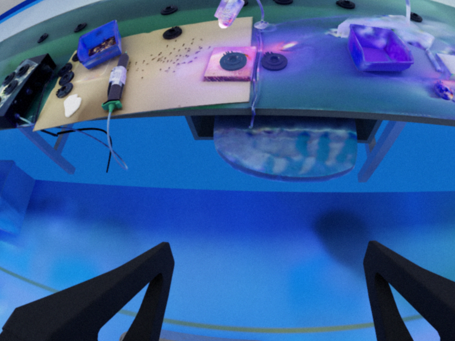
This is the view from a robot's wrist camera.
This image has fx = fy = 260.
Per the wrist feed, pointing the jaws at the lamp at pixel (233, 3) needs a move up.
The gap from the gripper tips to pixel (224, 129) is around 0.415 metres.
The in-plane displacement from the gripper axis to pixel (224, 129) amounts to 0.089 metres to the left and 0.062 metres down.
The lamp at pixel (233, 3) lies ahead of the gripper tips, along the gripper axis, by 0.399 metres.
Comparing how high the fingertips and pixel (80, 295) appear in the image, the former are higher.
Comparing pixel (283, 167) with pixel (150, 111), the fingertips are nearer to pixel (283, 167).
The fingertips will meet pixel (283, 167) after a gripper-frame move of 0.024 metres to the right, 0.106 metres down and 0.325 metres forward.
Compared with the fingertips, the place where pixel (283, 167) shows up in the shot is higher.
